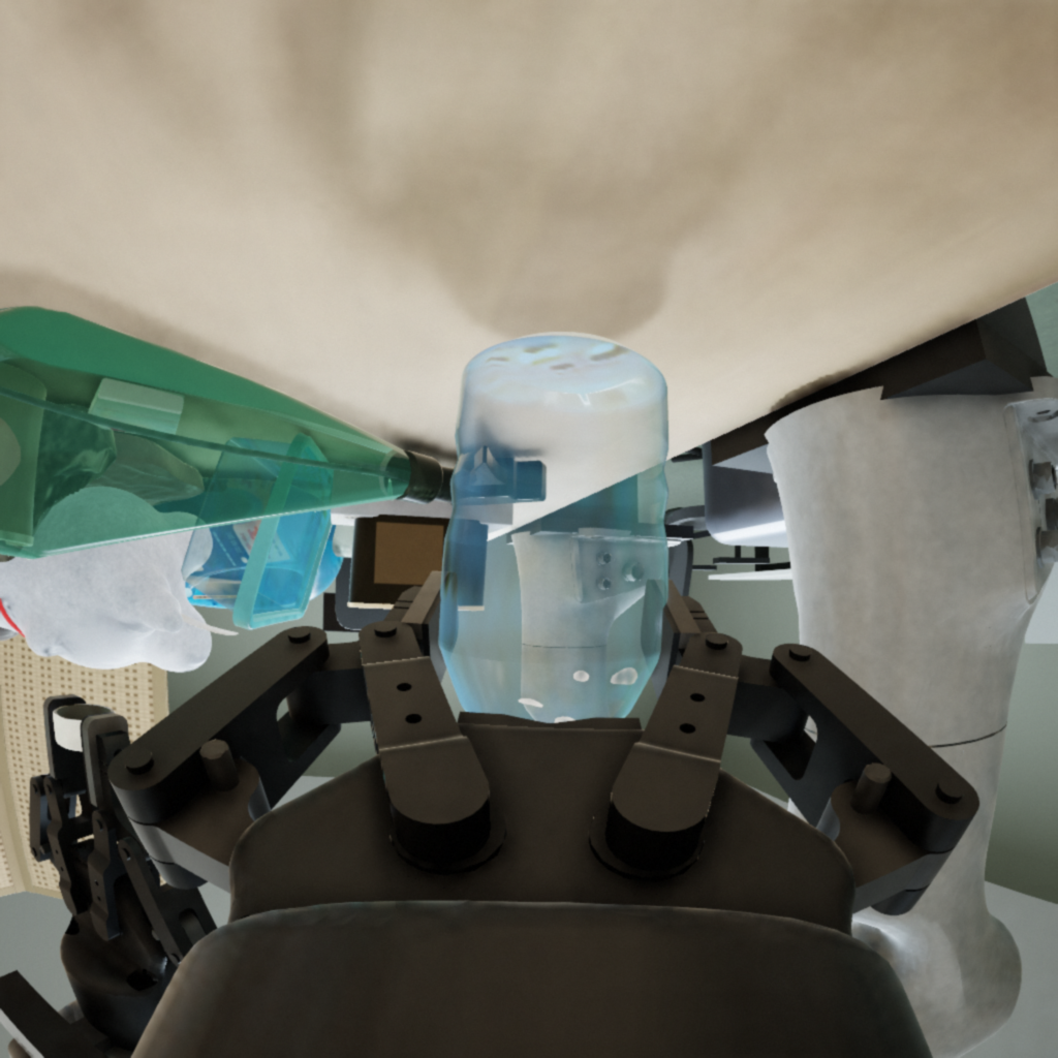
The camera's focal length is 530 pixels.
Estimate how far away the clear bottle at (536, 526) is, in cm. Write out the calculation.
Actual size ≈ 5.4 cm
Opposite edges: (449, 523), (665, 531)
Size in the image = √((665 − 449)² + (531 − 523)²) = 216 px
Depth = focal length × actual size / size in the image = 530 × 5.4 / 216 = 13.2 cm
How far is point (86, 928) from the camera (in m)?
0.14
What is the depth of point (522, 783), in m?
0.07
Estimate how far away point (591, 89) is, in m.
0.07
